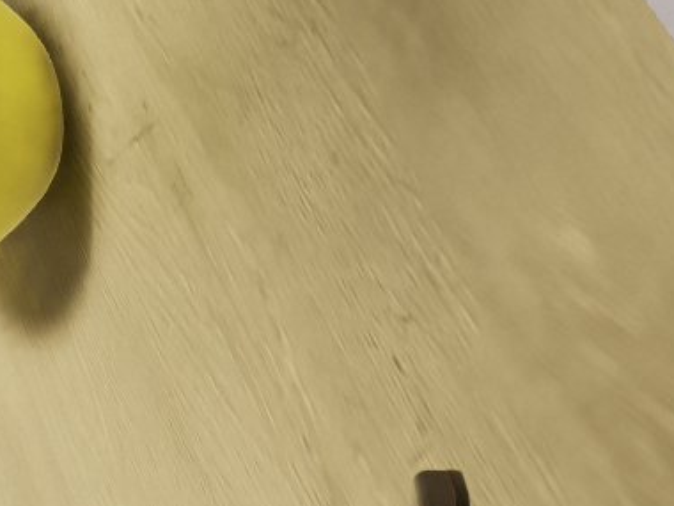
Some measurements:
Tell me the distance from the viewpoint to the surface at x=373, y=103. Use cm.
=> about 32.8cm
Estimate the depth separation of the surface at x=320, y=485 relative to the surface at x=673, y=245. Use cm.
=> about 12.0cm
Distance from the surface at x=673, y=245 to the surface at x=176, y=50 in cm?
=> about 22.1cm
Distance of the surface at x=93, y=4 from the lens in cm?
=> about 45.3cm
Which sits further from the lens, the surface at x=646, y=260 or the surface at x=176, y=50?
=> the surface at x=176, y=50
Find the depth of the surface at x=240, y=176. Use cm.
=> about 38.7cm
